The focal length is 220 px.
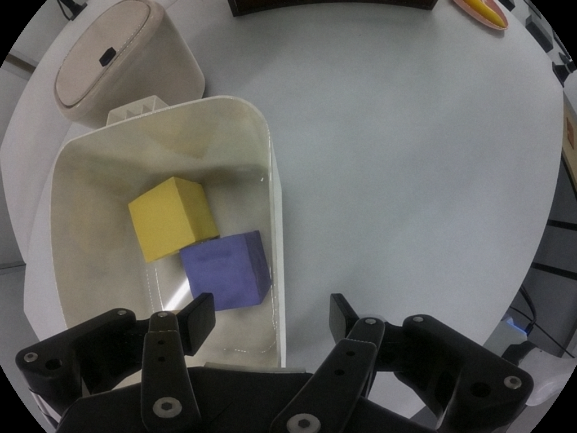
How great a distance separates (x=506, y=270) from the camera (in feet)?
0.71

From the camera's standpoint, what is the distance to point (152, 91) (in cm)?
15.2

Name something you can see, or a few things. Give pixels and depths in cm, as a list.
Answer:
- purple cube (231, 277): 17.2 cm
- yellow block (180, 219): 17.2 cm

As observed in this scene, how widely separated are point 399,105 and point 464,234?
181mm

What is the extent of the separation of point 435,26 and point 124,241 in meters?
0.56

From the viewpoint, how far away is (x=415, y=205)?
0.740ft

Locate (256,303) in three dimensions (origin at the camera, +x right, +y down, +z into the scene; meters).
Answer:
(-0.026, 0.070, 0.170)

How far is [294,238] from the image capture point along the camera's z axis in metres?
0.23

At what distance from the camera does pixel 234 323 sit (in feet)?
0.76

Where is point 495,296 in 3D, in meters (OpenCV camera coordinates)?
(0.309, 0.119, 0.217)

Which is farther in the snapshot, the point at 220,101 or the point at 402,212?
the point at 402,212

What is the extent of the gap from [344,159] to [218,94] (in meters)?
0.17

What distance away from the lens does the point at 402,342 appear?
65mm

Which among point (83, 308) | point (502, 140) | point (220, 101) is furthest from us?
point (502, 140)

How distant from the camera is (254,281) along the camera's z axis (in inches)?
6.77

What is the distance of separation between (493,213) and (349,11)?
0.36 meters

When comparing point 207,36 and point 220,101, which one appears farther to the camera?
point 207,36

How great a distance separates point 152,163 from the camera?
0.19 m
